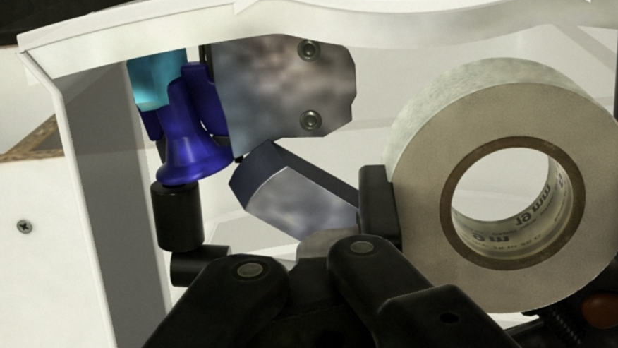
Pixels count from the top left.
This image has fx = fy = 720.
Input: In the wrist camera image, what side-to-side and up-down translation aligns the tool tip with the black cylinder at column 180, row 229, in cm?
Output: Left 8.0 centimeters / down 2.0 centimeters.
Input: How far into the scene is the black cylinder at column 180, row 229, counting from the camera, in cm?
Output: Approx. 19.8 centimeters.
